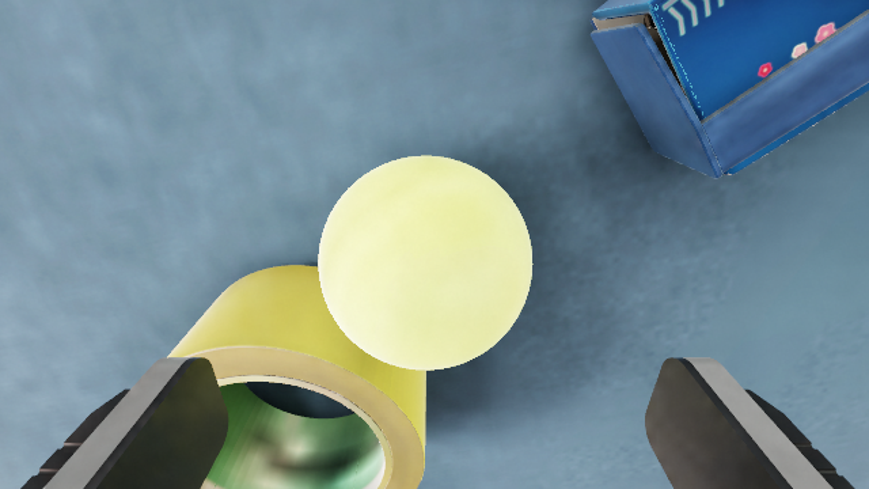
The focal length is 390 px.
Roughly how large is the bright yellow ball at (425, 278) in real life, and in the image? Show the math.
Physical span ≈ 5.7 cm
Opposite edges: (425, 156), (425, 369)
Span in the image = 369 − 156 = 213 px
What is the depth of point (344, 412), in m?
0.198
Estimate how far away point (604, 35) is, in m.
0.114
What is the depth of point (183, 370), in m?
0.067
